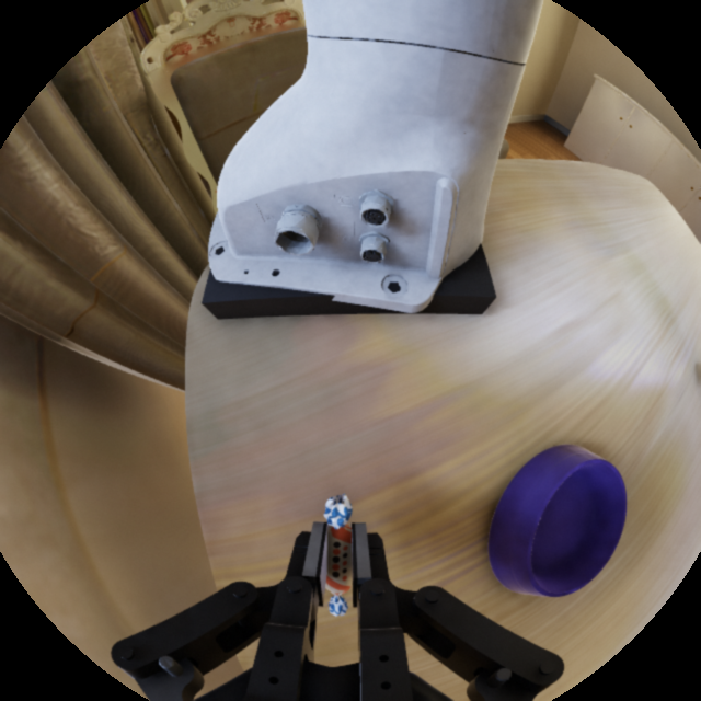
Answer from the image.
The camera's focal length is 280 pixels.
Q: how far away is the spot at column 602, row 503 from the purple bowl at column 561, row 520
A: 40 millimeters.
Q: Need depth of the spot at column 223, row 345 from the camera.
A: 194 millimeters.
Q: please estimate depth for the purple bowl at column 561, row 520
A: 137 millimeters.
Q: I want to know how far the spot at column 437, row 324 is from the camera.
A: 194 millimeters.
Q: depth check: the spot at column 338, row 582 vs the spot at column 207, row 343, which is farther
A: The spot at column 207, row 343.
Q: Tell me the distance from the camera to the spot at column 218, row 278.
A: 177 millimeters.
